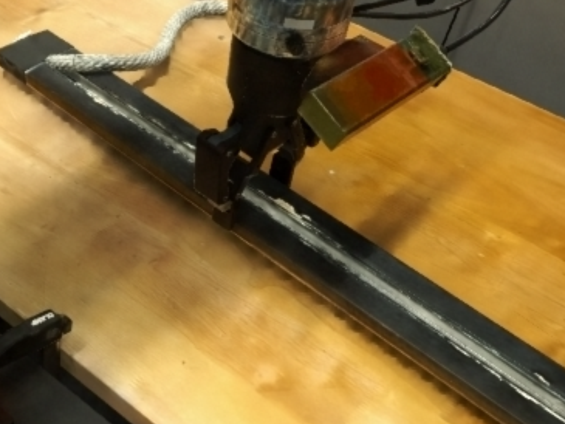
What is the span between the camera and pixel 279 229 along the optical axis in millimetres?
644

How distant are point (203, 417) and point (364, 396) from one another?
124mm

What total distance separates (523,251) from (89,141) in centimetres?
42.5

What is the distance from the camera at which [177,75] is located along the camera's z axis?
0.847 metres

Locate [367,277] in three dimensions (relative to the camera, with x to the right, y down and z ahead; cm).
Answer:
(7.0, 5.5, 63.3)

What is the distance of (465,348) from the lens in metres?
0.594

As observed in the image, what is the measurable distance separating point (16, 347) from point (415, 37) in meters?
0.362

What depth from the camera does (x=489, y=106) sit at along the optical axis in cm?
88.8

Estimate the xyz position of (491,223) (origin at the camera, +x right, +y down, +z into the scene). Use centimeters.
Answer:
(19.5, 1.3, 73.7)

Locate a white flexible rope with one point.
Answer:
(220, 6)

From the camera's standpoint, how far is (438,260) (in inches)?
27.08

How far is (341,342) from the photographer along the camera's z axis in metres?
0.600

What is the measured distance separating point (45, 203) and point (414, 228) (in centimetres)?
33.9

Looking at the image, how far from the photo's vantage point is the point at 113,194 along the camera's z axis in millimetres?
687

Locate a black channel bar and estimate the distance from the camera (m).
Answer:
[489, 375], 0.563 m

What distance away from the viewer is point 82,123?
0.731 meters
